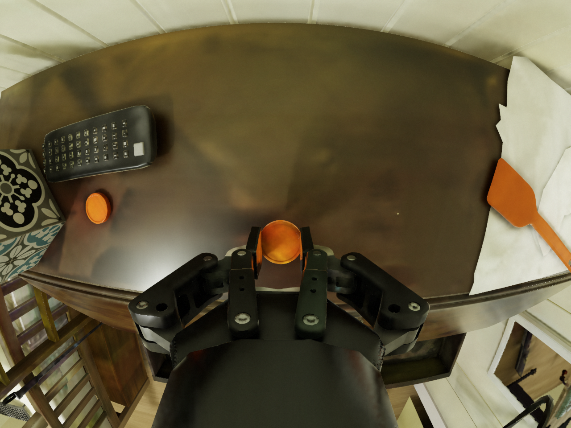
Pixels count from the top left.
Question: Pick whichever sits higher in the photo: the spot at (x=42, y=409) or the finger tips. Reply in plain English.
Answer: The finger tips are higher in the photo.

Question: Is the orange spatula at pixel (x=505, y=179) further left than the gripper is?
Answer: no

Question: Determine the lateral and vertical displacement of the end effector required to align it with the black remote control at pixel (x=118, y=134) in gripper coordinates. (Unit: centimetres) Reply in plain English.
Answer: Go 14.2 centimeters left and 8.2 centimeters up.

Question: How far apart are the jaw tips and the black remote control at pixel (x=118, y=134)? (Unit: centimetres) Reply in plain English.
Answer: The gap is 16.7 centimeters.

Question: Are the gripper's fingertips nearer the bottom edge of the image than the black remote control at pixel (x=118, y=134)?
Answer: Yes.

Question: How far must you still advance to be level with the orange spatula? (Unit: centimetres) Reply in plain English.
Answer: 3.6 centimeters along the approach axis.

